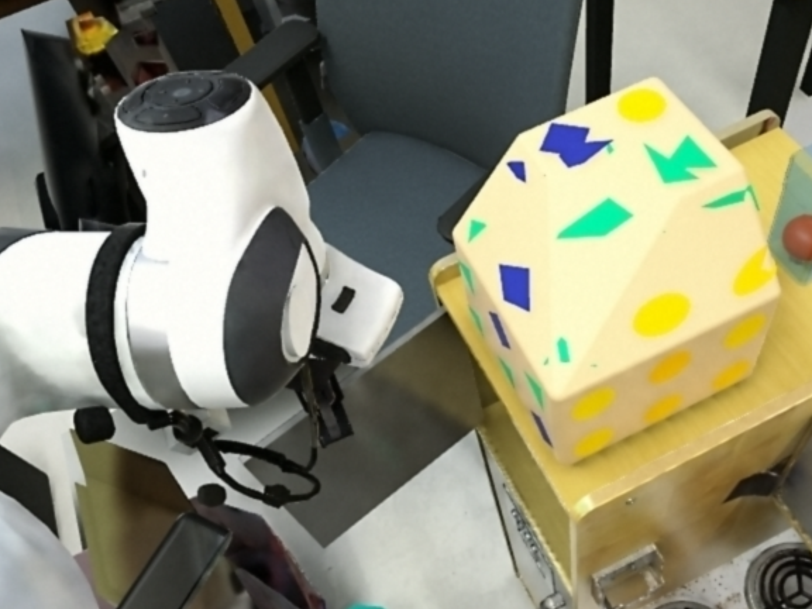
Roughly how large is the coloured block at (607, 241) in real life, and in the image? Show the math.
Real size ≈ 23.7 cm
Edge pixels: (548, 122), (688, 405)
Size in the image = sqrt((688 - 548)^2 + (405 - 122)^2) = 316 px
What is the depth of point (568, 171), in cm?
50.3
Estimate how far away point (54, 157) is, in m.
1.727
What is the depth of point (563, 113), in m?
1.169
